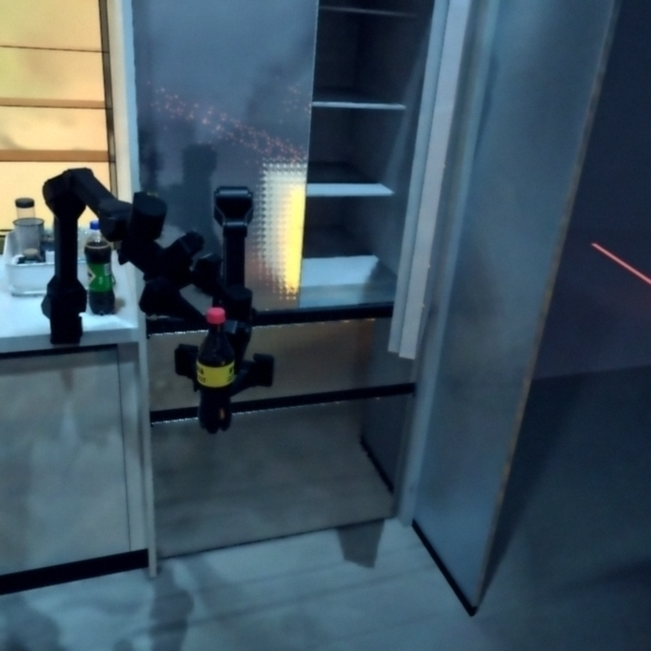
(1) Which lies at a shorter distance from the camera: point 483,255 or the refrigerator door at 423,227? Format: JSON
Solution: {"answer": "refrigerator door at 423,227"}
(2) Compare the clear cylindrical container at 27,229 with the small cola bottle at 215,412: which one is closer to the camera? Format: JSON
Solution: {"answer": "small cola bottle"}
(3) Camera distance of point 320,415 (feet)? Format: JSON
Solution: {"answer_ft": 6.6}
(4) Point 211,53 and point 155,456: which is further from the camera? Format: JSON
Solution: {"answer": "point 155,456"}
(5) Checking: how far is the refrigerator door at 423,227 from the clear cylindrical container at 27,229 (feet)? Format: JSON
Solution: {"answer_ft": 3.6}
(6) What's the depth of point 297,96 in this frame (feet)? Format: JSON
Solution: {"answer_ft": 5.2}
